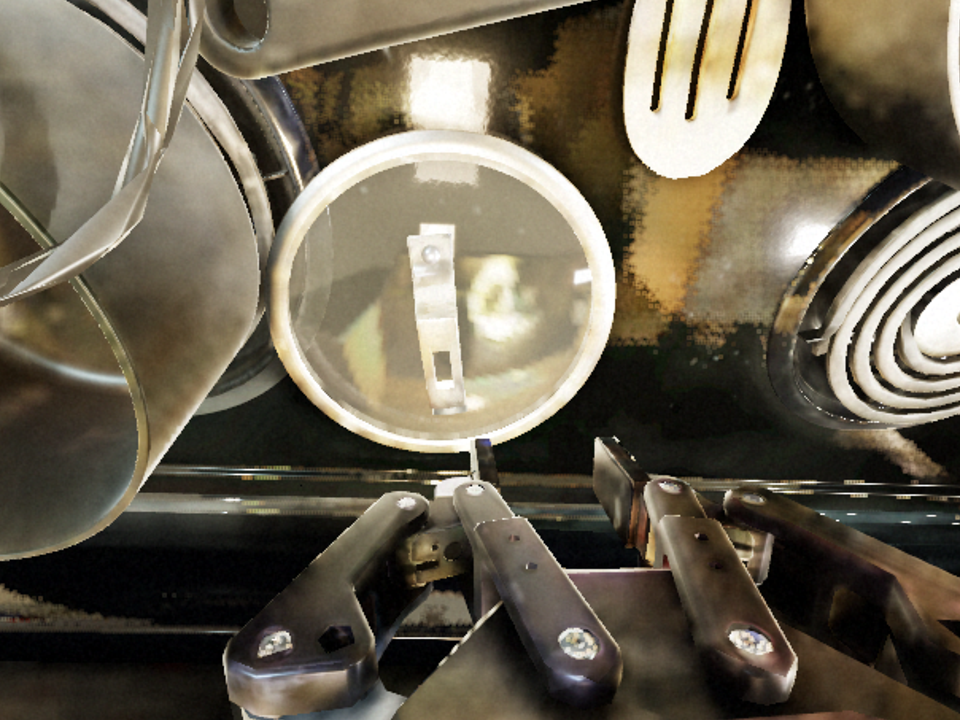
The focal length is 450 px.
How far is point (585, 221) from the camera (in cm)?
20.5
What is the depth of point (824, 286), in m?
0.276
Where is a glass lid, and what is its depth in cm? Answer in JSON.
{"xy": [496, 283], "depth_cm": 21.4}
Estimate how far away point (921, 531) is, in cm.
33.8
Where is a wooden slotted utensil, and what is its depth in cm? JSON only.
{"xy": [695, 147], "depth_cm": 19.0}
